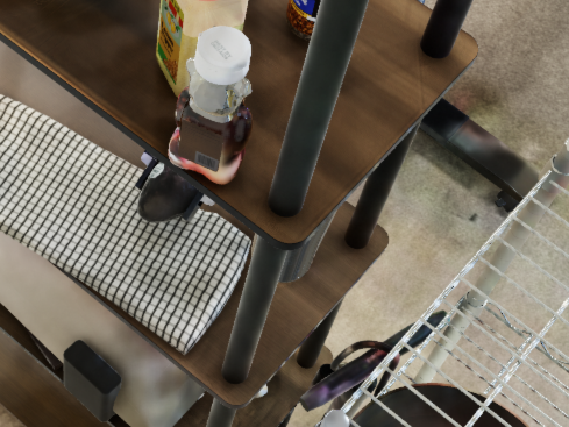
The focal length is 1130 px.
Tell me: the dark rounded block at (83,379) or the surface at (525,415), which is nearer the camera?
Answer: dark rounded block at (83,379)
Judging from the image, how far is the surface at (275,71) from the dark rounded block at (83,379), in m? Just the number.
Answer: 0.62
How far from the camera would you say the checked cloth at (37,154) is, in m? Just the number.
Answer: 1.32
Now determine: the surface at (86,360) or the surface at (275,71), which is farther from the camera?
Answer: surface at (86,360)
